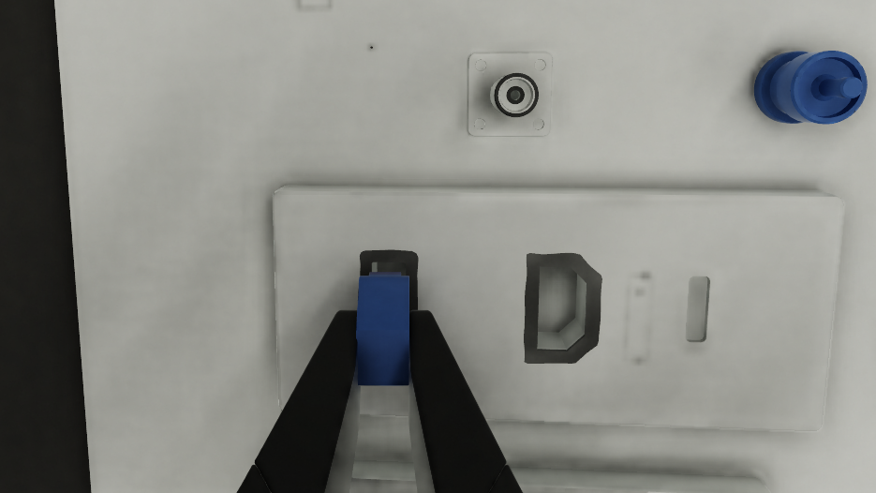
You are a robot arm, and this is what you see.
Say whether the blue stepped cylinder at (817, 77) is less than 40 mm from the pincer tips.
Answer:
No
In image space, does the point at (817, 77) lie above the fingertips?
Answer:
Yes
